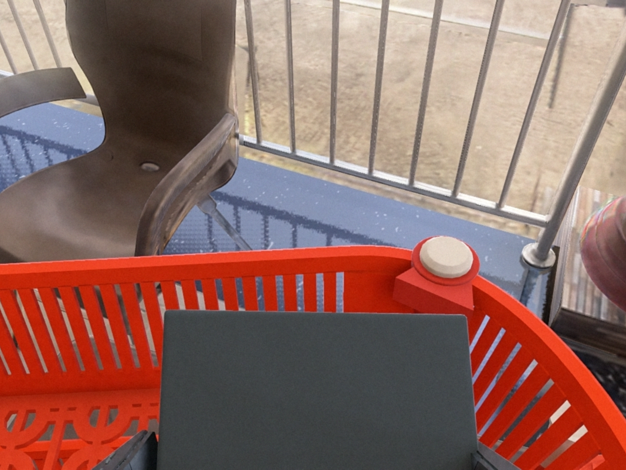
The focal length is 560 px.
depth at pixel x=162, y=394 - 11.1 cm.
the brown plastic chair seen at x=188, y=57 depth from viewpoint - 103.6 cm.
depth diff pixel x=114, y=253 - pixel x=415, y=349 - 84.4 cm.
